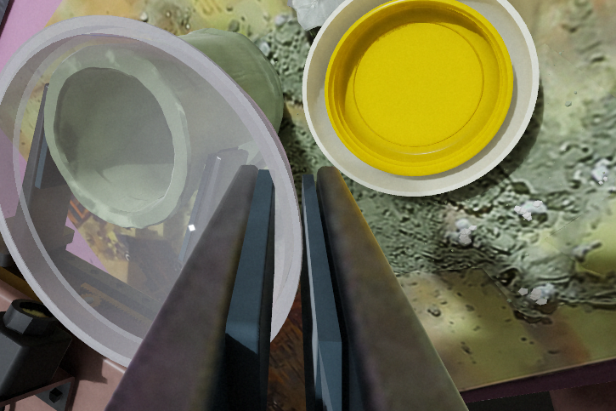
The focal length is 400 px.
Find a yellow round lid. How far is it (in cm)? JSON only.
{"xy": [421, 53], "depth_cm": 15.6}
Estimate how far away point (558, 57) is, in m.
0.149
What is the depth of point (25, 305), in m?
0.143
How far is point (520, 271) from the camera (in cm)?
17.7
